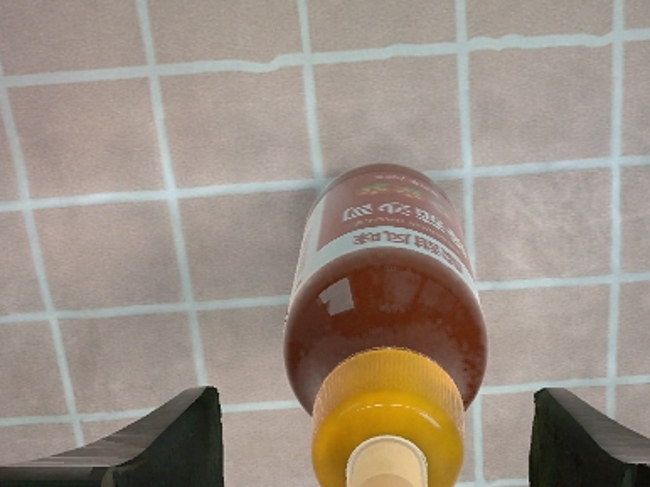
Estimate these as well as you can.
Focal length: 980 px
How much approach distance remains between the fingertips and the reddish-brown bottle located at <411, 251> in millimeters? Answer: 46 mm.
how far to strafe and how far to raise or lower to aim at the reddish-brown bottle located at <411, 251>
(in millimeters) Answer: 8 mm to the right and 27 mm up in the tool frame.
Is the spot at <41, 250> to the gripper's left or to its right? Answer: Hmm, left.
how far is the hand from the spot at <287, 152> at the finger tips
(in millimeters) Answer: Distance is 141 mm.
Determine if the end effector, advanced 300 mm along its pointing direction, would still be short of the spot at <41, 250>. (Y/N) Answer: N
